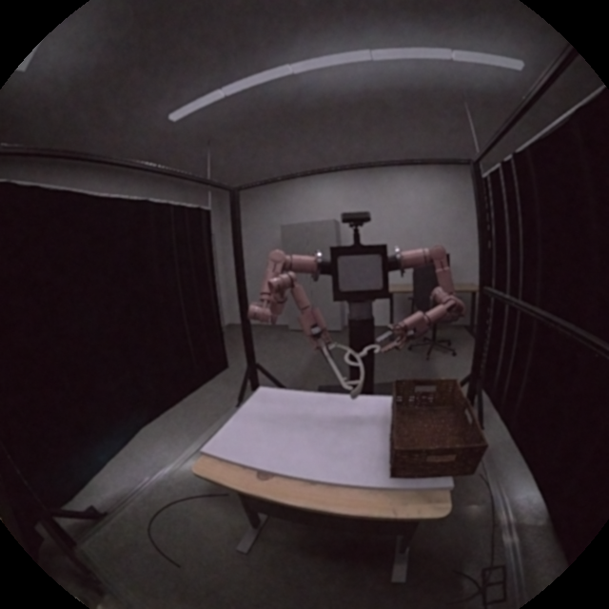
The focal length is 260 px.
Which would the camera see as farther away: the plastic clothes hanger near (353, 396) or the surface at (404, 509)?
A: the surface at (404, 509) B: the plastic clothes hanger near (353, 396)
B

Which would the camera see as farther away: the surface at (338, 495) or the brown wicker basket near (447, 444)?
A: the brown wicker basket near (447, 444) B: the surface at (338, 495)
A

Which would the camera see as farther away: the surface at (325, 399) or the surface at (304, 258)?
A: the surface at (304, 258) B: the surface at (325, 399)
A

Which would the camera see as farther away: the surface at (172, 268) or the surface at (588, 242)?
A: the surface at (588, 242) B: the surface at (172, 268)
B

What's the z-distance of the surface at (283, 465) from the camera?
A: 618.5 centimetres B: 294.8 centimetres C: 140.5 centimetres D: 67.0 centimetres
D

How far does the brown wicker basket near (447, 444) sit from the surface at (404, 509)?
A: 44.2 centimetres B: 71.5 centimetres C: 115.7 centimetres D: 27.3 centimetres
D

